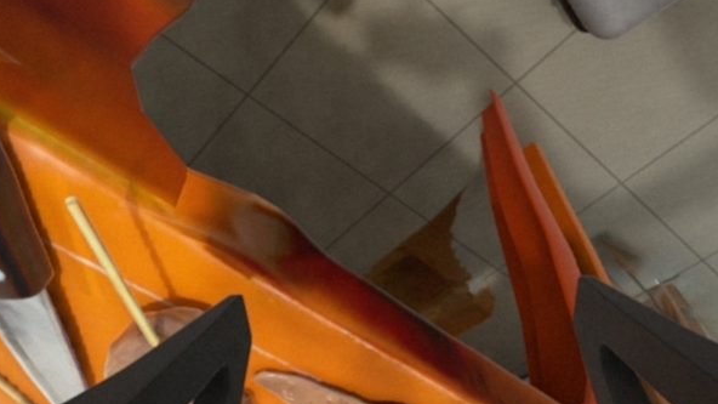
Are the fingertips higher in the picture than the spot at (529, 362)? Yes.
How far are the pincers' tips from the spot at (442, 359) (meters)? I estimate 0.192 meters.
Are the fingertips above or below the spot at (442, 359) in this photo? The fingertips appear above the spot at (442, 359) in the photo.
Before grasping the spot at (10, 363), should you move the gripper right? no
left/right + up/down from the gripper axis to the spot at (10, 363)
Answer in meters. It's 0.206 meters left and 0.128 meters down in the gripper's frame.
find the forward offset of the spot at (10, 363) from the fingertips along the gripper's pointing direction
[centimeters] Looks like 10.6 centimeters.
